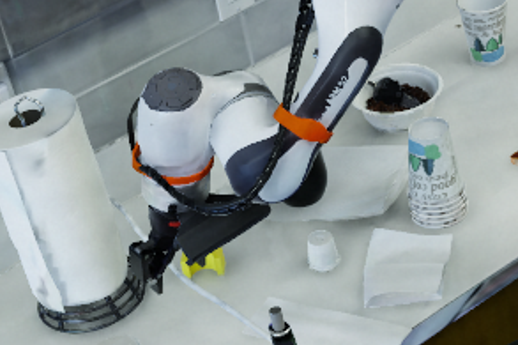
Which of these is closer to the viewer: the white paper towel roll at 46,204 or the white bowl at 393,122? The white paper towel roll is nearer the lens.
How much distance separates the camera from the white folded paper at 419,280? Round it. Close to 2.2 metres.
